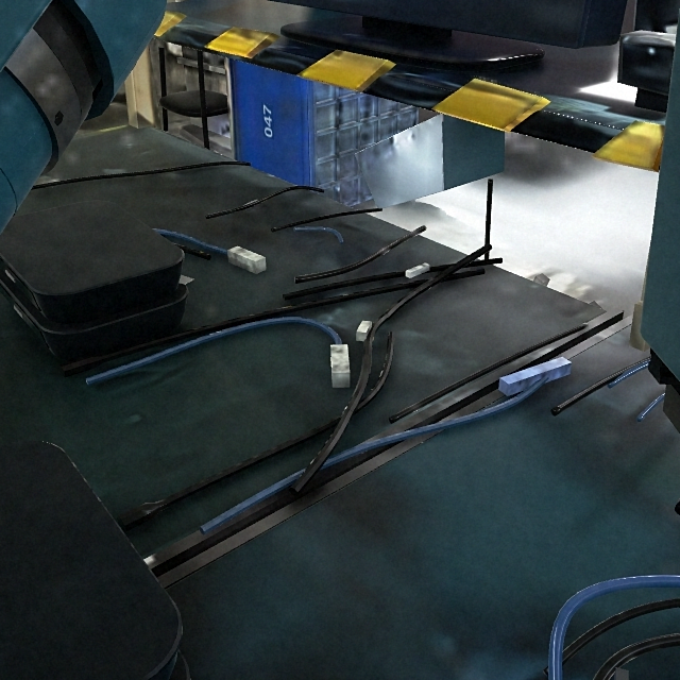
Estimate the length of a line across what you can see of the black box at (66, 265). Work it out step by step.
True size ≈ 11.6 cm
Edges: (9, 278), (171, 242)
Apparent size = √((171 - 9)² + (278 - 242)²) = 166 px
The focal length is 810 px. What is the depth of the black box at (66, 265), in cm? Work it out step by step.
Depth = focal length · true size / apparent size = 810 · 11.6 / 166 = 56.6 cm
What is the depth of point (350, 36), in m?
0.813
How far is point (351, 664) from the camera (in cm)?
34.8
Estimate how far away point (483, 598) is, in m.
0.379
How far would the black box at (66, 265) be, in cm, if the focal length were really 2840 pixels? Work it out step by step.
Depth = focal length · true size / apparent size = 2840 · 11.6 / 166 = 198.5 cm
